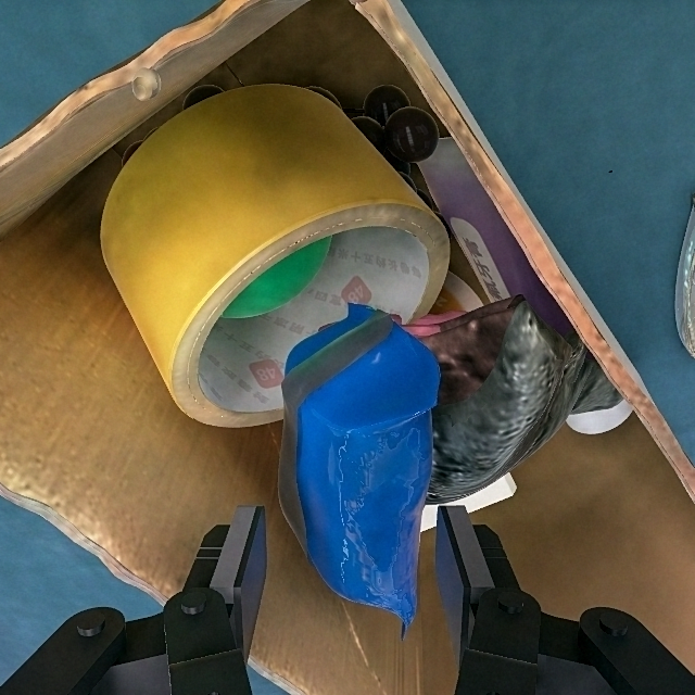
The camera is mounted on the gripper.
- 0.2 metres — is the blue packet located at [380, 382] closer than that to the camera?
A: Yes B: No
- A
- Estimate the distance between the camera and the spot at pixel [149, 472].
A: 0.28 metres B: 0.10 metres C: 0.20 metres D: 0.14 metres
- C
- Please tell me the depth of the spot at pixel [329, 429] as seen from the camera.
A: 0.17 metres B: 0.37 metres C: 0.04 metres D: 0.08 metres
- A
- Length of the straight line joining the blue packet located at [380, 382] and the spot at pixel [329, 429]? A rough figure will do.
- 0.02 metres
- Where along the depth axis is the spot at pixel [495, 551], counting from the camera?
A: 0.45 metres B: 0.27 metres C: 0.09 metres D: 0.16 metres
- D
